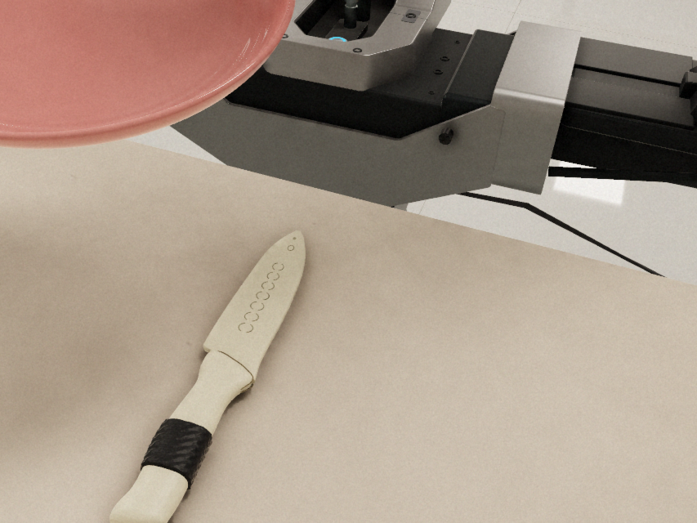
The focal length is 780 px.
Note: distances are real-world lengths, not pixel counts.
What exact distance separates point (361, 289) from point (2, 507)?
198 mm

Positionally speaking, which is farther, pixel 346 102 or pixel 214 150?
pixel 214 150

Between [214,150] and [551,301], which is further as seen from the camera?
[214,150]

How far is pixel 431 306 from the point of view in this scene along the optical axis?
1.345ft

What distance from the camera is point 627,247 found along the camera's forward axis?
1751 millimetres

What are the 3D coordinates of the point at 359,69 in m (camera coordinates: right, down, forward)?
(0.009, -0.146, 0.590)

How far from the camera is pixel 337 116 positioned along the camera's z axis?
2.024ft

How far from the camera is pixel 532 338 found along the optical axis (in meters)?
0.396

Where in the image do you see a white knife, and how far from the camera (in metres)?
(194, 431), 0.324 metres

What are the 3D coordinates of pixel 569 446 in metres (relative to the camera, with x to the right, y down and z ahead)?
(0.099, 0.083, 0.347)

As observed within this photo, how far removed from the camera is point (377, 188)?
0.643 metres

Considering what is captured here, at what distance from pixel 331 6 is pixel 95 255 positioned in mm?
382

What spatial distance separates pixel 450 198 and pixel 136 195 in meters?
1.437

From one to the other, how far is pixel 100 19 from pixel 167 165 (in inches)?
6.93

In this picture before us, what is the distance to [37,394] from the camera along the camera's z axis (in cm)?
35.3

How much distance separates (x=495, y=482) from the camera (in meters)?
0.331

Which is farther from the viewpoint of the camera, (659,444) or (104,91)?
(659,444)

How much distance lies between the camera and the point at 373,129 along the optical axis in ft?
2.015
